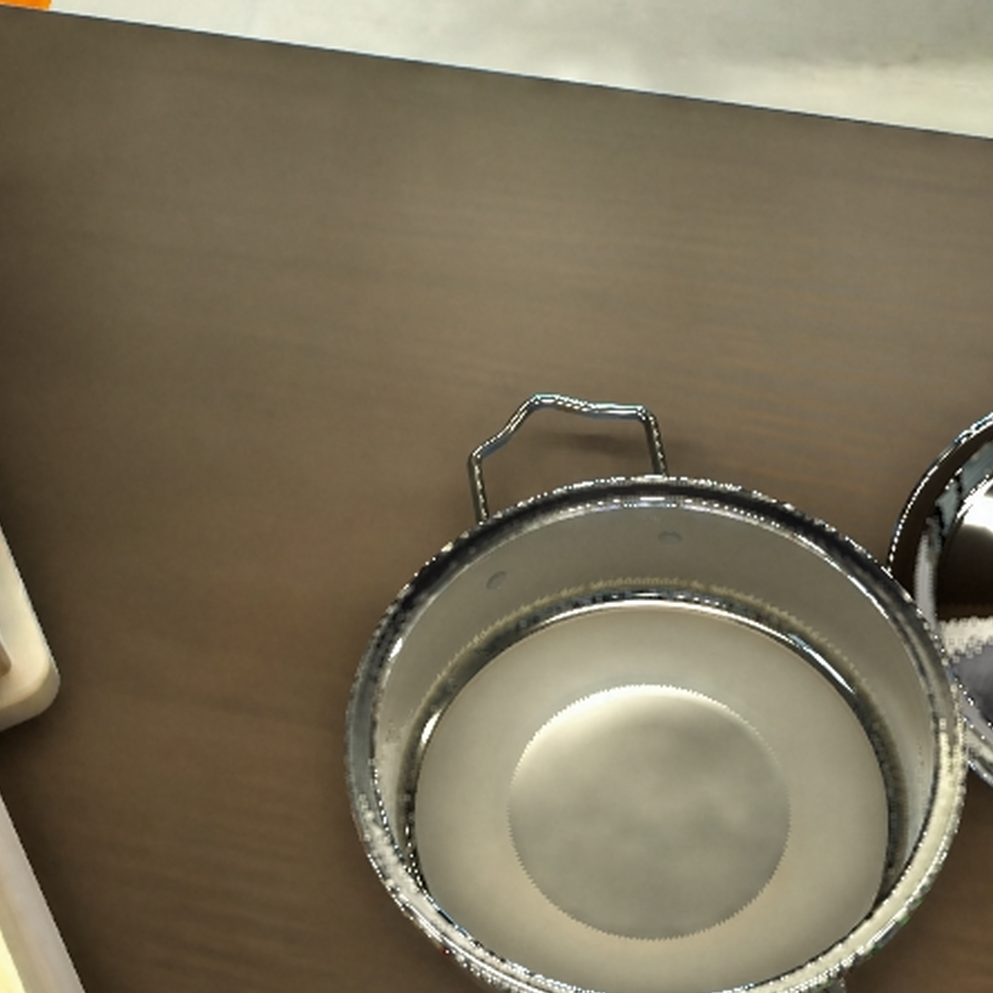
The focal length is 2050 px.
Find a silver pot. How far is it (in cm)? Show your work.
Location: (574, 837)
Edges: (473, 981), (881, 564)
Apparent span = √((881 - 473)² + (981 - 564)²) = 583 px
Physical span ≈ 9.8 cm
Distance = focal length · physical span / apparent span = 2050 · 9.8 / 583 = 34.5 cm
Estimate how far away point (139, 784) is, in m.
0.369
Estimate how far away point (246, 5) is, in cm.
148.8
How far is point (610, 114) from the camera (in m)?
0.437
